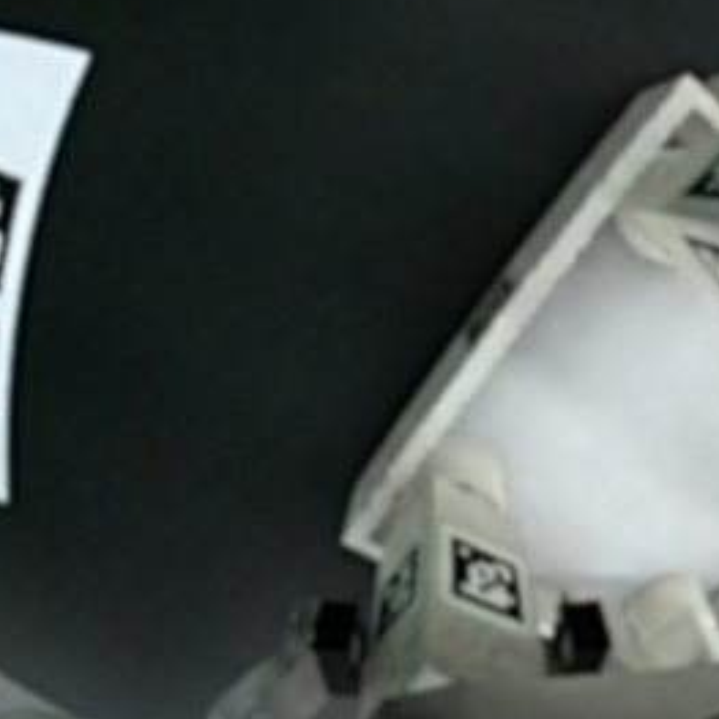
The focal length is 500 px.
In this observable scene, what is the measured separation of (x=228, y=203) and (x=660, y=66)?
0.443 ft

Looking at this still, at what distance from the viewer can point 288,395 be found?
170mm

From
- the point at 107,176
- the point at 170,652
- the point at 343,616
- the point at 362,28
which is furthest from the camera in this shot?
the point at 170,652

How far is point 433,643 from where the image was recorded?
0.259 feet

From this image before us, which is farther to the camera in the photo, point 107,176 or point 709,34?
point 107,176

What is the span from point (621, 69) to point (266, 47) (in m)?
0.102

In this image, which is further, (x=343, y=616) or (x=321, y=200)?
(x=321, y=200)

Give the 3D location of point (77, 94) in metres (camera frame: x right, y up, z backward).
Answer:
(-0.101, 0.098, -0.145)

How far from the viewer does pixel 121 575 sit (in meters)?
0.219

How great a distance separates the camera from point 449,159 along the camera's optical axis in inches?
5.40

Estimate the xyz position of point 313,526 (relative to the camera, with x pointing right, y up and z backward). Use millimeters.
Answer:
(-19, -64, -188)

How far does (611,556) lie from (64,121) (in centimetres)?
26.0

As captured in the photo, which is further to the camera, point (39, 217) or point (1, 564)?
point (1, 564)

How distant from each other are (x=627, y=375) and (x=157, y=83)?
17.7cm

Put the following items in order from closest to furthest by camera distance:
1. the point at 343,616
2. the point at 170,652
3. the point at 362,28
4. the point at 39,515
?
the point at 343,616 → the point at 362,28 → the point at 39,515 → the point at 170,652

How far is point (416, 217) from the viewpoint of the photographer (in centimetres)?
14.4

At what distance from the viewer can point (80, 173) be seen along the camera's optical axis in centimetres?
15.5

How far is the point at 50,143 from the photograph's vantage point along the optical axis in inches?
5.97

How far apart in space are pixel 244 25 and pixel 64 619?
1.025 feet

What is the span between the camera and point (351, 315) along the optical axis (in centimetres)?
15.8

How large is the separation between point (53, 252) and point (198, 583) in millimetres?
156

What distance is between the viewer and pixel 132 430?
0.186 metres

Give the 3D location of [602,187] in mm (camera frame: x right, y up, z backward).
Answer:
(53, 43, -103)
